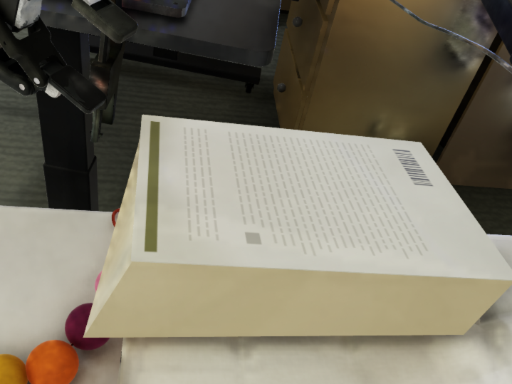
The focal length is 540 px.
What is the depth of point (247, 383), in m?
0.273
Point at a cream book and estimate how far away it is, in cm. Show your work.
Location: (330, 240)
Edges: (115, 226), (480, 226)
Apparent size = 480 − 115 = 365 px
Real size ≈ 21.4 cm
Distance = focal length × real size ÷ apparent size = 540 × 21.4 ÷ 365 = 31.7 cm
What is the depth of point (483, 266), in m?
0.297
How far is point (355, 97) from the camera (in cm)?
143.2
